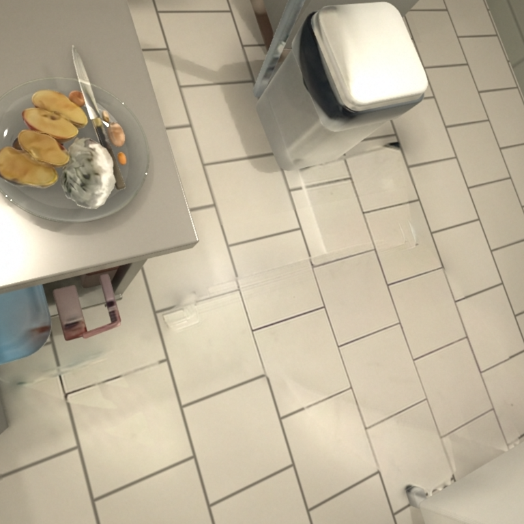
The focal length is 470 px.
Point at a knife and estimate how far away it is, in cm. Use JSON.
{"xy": [97, 124], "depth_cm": 67.7}
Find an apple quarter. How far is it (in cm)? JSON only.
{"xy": [47, 99], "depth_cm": 64.1}
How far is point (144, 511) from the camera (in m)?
1.41
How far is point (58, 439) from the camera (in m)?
1.37
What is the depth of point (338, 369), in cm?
176.8
